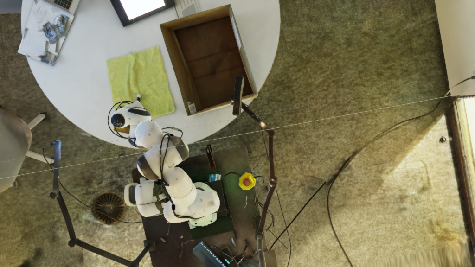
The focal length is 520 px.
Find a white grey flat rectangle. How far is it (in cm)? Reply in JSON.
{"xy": [45, 35], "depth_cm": 272.5}
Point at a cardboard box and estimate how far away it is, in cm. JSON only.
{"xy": [192, 42], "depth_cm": 272.2}
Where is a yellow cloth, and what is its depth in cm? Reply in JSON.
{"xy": [159, 95], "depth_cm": 274.0}
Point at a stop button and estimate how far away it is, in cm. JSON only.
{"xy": [250, 181], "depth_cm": 261.6}
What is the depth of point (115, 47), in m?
2.736
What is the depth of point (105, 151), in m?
3.473
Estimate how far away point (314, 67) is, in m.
3.450
